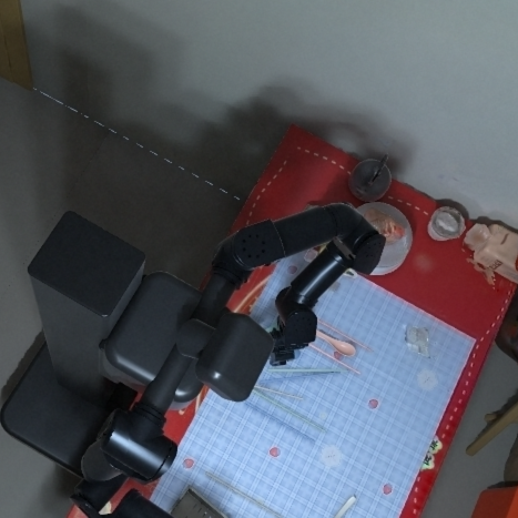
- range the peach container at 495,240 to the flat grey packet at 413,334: 0.37 meters
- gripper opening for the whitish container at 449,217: 0.11 meters
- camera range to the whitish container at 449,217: 2.42 meters
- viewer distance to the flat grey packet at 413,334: 2.34 meters
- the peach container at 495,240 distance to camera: 2.37 meters
